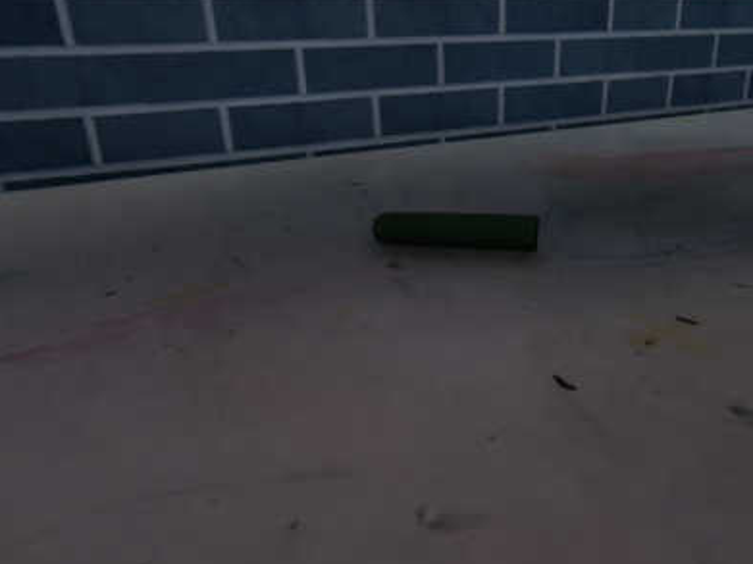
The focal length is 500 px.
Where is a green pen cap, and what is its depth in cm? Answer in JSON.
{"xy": [426, 235], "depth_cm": 17.5}
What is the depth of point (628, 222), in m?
0.200
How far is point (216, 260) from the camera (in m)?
0.183
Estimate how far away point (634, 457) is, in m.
0.082
